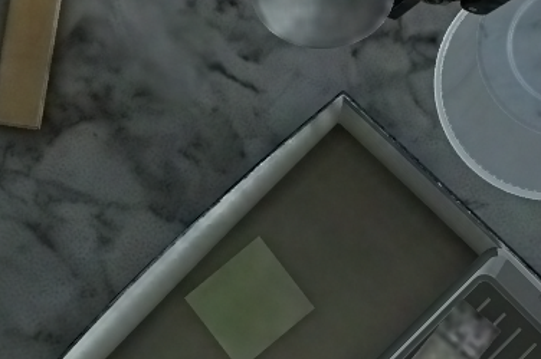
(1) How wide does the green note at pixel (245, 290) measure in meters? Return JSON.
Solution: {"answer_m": 0.05}
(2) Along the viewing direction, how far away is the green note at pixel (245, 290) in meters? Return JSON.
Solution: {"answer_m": 1.57}
